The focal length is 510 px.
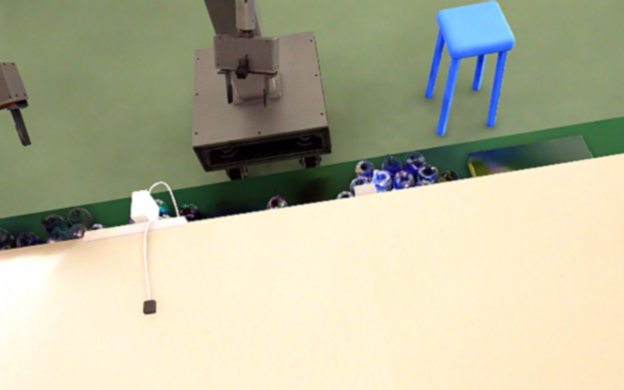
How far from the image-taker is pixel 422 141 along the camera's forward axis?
2305mm

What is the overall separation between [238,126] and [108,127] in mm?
979

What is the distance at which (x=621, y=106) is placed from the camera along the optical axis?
2.281 metres

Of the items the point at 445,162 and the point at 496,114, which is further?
the point at 496,114

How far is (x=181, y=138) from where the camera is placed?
8.121 feet

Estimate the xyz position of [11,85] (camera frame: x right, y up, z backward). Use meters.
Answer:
(-0.643, 0.235, -1.095)

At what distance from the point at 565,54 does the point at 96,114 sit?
2.353 metres

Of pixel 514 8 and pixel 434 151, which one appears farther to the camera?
pixel 514 8

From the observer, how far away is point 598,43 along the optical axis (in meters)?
2.490

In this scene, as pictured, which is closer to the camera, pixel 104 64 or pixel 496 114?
pixel 496 114

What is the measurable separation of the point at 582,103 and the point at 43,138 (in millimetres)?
2593

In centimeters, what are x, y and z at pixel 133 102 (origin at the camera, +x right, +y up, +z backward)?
(-92.2, 47.5, -263.9)

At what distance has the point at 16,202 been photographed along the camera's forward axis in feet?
7.838

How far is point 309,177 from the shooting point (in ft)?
4.491

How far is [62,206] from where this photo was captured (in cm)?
234.7

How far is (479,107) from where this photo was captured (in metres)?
2.369

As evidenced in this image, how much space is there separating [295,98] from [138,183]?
89.2cm
